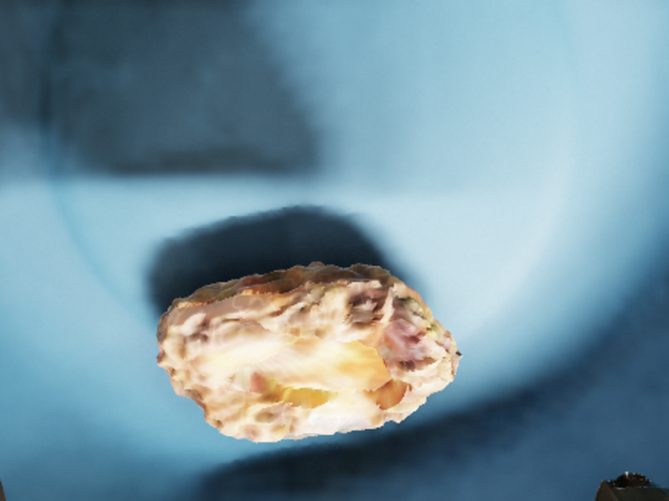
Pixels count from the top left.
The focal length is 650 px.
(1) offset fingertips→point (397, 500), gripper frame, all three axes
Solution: 0.021 m to the right, 0.050 m down, 0.051 m forward
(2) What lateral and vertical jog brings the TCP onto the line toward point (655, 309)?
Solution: 0.076 m to the right, 0.001 m up
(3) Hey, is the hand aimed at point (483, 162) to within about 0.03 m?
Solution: no
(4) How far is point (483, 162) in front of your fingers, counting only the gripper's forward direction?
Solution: 0.073 m
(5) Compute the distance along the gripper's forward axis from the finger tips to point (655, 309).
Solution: 0.060 m
